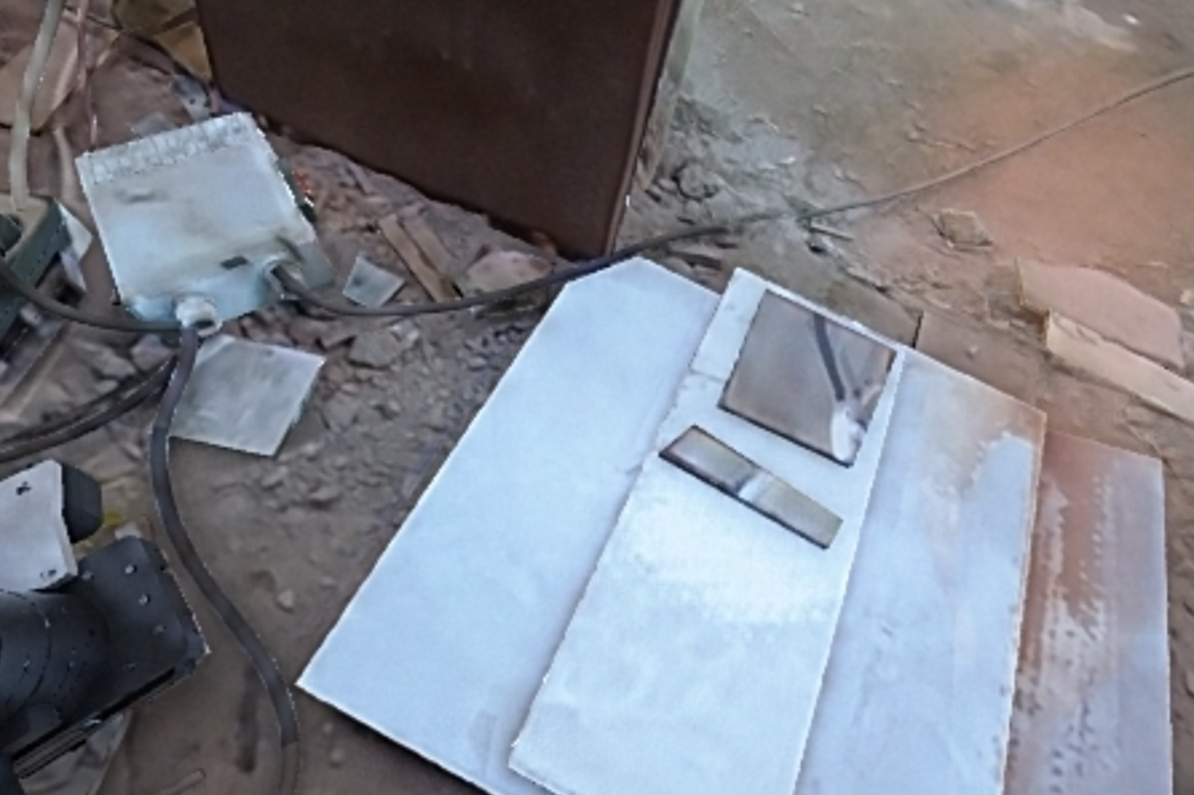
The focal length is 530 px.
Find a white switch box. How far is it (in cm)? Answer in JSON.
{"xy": [207, 269], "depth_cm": 38.8}
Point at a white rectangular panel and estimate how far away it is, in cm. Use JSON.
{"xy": [745, 641], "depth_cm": 34.6}
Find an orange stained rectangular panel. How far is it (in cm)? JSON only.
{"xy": [1098, 520], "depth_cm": 43.5}
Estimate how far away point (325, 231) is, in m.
0.47
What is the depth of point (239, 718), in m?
0.32
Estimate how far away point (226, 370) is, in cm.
40.1
